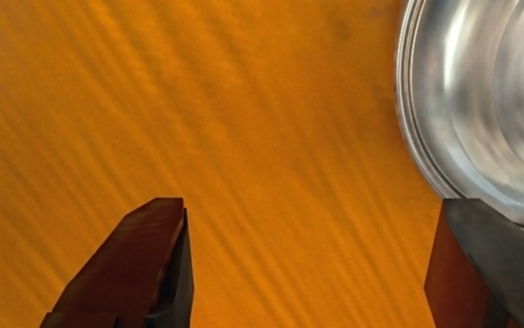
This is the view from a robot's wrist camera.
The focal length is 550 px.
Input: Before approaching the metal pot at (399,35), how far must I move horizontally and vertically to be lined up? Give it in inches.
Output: Right 0.7 inches, up 1.6 inches
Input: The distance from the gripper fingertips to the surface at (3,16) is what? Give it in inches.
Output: 4.0 inches
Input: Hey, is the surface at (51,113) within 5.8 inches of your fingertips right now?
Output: Yep
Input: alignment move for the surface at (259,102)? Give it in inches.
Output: Left 0.4 inches, up 0.6 inches
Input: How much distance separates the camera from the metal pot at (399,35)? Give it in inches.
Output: 4.7 inches
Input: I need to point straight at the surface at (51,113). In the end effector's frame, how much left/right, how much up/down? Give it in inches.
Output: Left 2.8 inches, up 0.5 inches
